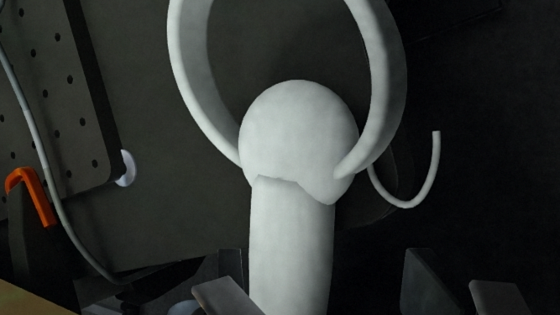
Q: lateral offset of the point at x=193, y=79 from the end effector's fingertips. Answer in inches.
Left by 1.6 in

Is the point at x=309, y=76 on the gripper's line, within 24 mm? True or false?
False

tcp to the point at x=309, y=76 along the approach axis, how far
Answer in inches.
3.8 in

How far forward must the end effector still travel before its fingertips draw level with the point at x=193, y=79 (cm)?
7.3 cm

